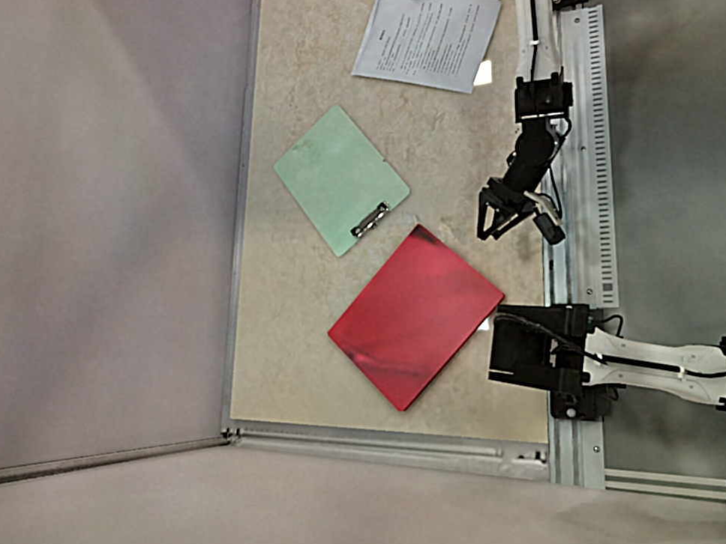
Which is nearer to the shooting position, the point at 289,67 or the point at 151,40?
the point at 151,40

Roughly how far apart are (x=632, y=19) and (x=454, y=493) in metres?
0.933

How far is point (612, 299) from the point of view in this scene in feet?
3.219

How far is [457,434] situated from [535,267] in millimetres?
352

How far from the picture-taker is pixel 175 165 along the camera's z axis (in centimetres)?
121.2

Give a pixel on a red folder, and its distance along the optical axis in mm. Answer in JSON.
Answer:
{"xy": [388, 350], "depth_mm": 1123}

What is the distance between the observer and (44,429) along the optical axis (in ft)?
2.986

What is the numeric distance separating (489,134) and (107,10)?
789mm

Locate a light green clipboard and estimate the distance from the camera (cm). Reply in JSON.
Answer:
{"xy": [355, 182], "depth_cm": 124.5}

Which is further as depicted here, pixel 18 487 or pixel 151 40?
pixel 151 40

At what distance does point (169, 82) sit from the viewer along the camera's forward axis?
1206 millimetres

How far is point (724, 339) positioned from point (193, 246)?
1.018 meters

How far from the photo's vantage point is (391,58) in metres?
1.260

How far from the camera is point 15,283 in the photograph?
878mm

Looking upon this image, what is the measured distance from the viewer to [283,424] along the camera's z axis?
1.235 meters

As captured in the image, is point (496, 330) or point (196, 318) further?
point (196, 318)

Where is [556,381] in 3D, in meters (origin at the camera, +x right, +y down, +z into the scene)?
(0.202, 0.115, 0.576)

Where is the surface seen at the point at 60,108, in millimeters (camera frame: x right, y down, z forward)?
(-529, -286, 963)

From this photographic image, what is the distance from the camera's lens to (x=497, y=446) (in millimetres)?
1036
